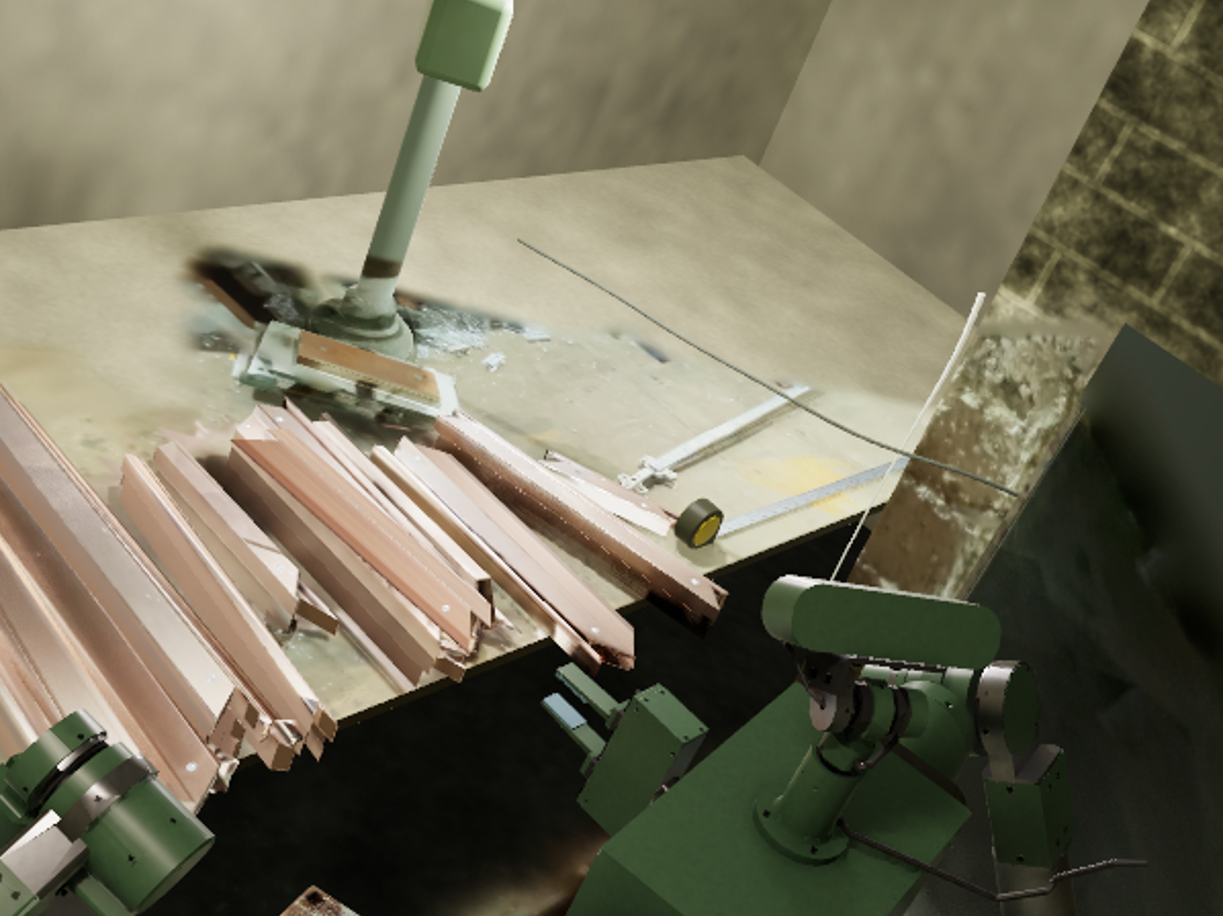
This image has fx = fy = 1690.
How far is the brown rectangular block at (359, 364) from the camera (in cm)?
211.2
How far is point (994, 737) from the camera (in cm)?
143.0
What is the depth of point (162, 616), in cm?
158.9
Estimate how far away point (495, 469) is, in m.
2.081
